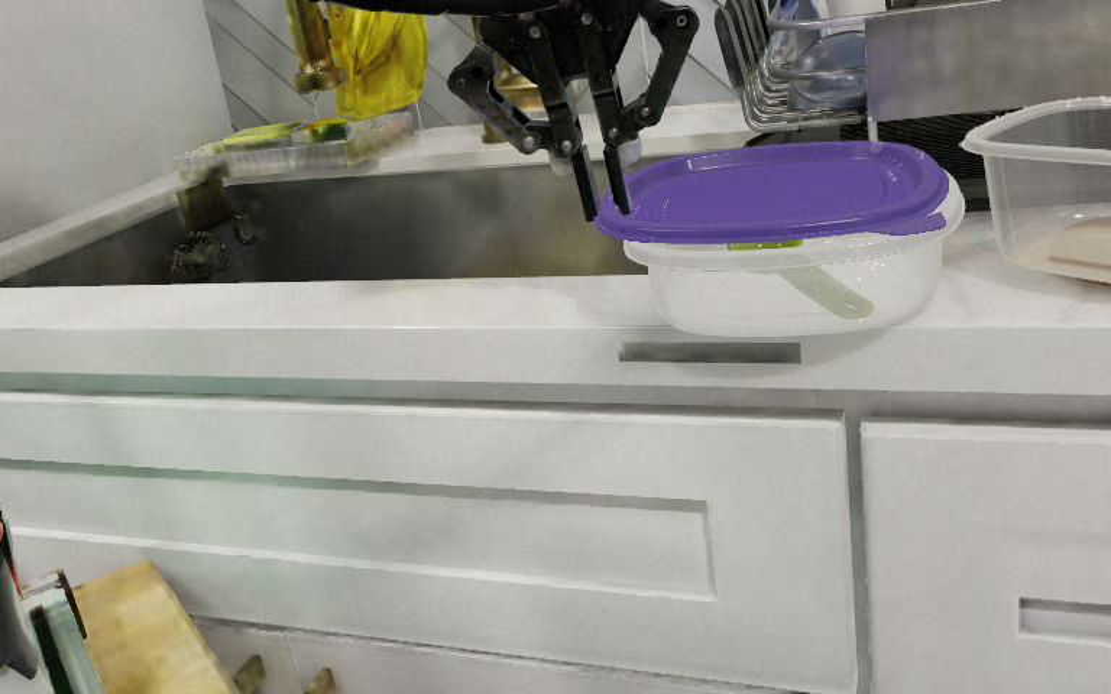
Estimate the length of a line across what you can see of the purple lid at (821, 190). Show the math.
Real size ≈ 17.3 cm
Edge pixels: (600, 201), (948, 184)
Size in the image = √((948 - 600)² + (201 - 184)²) = 348 px
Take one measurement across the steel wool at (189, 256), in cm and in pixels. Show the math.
Real size ≈ 6.2 cm
Edge pixels: (170, 256), (224, 256)
Size in the image = 224 - 170 = 54 px
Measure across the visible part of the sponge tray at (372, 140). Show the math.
Real size ≈ 27.4 cm
Edge pixels: (176, 168), (413, 133)
Size in the image = √((413 - 176)² + (168 - 133)²) = 240 px
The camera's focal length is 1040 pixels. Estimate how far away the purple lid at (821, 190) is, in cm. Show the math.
Distance = focal length × real size / size in the image = 1040 × 17.3 / 348 = 51.7 cm
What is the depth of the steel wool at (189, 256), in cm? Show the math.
Distance = focal length × real size / size in the image = 1040 × 6.2 / 54 = 119.4 cm
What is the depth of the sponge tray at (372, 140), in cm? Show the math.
Distance = focal length × real size / size in the image = 1040 × 27.4 / 240 = 118.7 cm
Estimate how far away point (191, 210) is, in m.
1.163
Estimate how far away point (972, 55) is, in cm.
60.1
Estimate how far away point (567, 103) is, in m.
0.524
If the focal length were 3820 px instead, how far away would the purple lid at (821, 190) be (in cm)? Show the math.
Distance = focal length × real size / size in the image = 3820 × 17.3 / 348 = 189.9 cm
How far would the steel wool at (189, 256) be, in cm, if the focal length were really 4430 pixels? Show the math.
Distance = focal length × real size / size in the image = 4430 × 6.2 / 54 = 508.6 cm
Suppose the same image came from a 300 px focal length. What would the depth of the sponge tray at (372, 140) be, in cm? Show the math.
Distance = focal length × real size / size in the image = 300 × 27.4 / 240 = 34.2 cm
